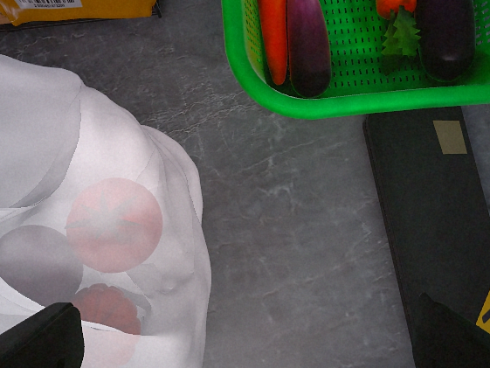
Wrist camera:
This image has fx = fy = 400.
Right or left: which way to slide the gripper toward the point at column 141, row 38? left
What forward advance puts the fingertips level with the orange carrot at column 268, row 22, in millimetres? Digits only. 339
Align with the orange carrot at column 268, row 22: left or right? right
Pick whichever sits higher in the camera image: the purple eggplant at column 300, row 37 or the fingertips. The purple eggplant at column 300, row 37.
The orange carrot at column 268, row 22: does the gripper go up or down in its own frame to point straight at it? up
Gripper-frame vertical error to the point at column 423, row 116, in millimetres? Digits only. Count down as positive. 38
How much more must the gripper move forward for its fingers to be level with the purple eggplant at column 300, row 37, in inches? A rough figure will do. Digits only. 13
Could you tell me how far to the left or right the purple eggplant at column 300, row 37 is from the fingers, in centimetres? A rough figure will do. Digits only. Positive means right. 4
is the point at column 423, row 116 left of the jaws Nope.
